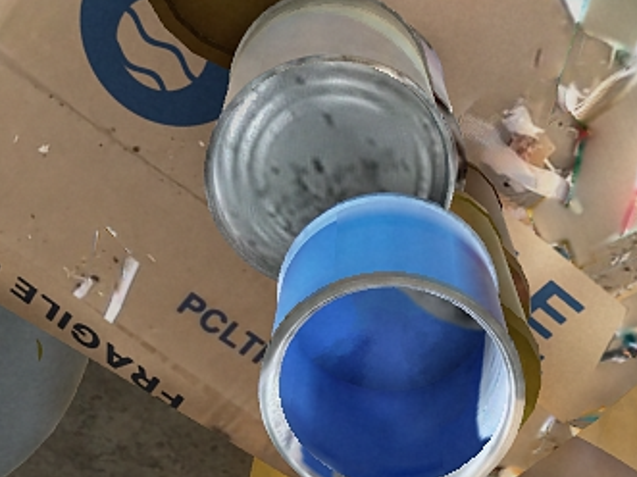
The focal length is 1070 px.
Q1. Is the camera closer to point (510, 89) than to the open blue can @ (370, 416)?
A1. no

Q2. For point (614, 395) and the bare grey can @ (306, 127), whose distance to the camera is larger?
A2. point (614, 395)

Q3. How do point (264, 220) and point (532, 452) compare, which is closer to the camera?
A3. point (264, 220)

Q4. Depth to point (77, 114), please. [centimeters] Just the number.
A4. 53.2

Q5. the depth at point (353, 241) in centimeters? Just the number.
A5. 29.3

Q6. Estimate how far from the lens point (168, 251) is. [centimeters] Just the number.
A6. 56.1

